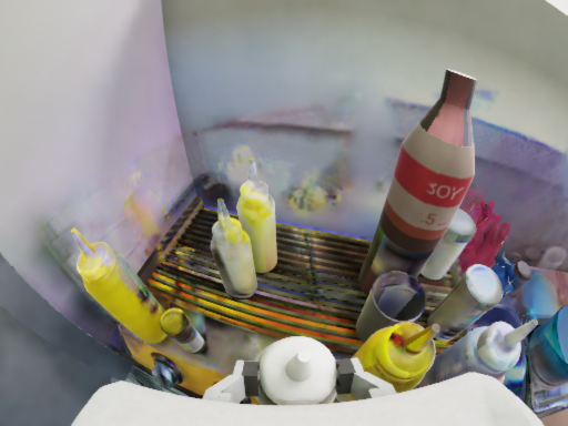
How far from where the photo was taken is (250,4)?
1.127ft

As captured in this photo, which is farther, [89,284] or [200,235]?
[200,235]

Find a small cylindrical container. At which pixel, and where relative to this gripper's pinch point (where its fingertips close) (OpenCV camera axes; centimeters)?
(189, 335), offset (-12.5, 5.2, 12.8)

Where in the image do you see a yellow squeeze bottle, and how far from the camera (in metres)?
(134, 313), 0.249 metres

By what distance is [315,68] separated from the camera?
0.403 m

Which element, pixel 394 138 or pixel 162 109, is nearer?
pixel 394 138

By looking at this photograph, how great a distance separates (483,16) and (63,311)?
2.981 ft

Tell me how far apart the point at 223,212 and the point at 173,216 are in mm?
427

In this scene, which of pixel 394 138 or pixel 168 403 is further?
pixel 394 138

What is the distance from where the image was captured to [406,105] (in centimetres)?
39.7

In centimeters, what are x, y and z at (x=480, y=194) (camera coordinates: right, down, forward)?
(46.0, -4.3, 45.1)

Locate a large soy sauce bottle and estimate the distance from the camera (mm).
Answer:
(432, 182), 202 mm

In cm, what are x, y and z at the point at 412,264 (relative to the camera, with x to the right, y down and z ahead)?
(15.9, 6.4, 27.6)

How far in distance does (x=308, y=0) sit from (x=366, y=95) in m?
0.208

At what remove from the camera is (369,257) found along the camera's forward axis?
0.332m

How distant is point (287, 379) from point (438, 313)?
0.283 meters

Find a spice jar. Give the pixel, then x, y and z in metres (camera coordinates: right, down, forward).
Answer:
[479, 288], at (0.236, 0.091, 0.224)

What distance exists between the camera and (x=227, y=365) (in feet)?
0.971

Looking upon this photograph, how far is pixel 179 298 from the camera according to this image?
1.226ft

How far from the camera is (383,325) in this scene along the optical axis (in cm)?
24.6

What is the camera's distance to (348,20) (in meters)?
0.326
